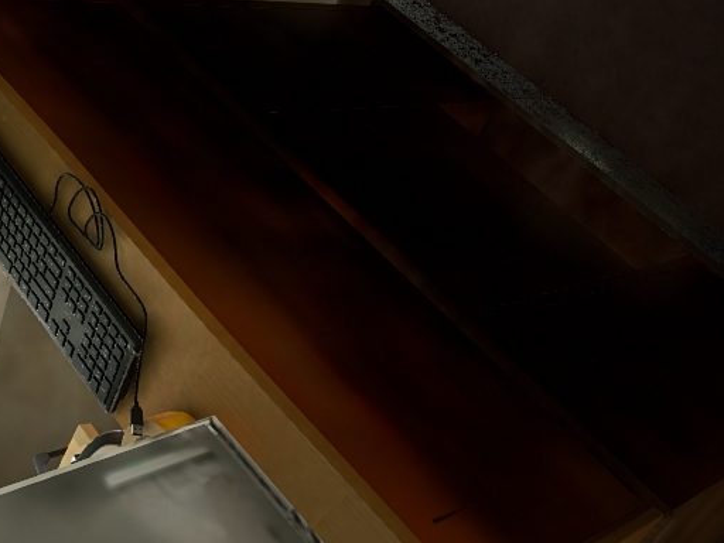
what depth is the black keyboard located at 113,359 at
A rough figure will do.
It's about 1.3 m away.

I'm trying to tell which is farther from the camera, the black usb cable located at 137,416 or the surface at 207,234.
The surface at 207,234.

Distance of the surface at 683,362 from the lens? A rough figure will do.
Estimated at 1.7 m.

